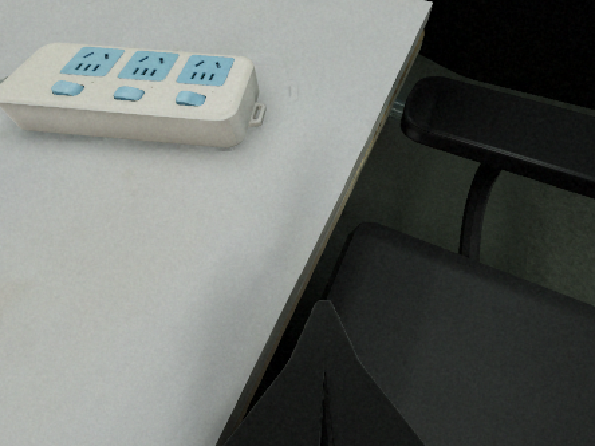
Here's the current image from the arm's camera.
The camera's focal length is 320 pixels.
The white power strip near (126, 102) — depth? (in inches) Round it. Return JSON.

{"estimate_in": 8}

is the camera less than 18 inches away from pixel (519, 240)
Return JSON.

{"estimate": false}

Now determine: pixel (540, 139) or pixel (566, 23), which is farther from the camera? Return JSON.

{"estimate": "pixel (566, 23)"}

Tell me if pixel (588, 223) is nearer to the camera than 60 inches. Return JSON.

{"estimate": true}

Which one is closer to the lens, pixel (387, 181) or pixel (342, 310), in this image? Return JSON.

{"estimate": "pixel (342, 310)"}

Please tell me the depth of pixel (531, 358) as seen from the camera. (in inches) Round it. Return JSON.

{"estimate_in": 13}

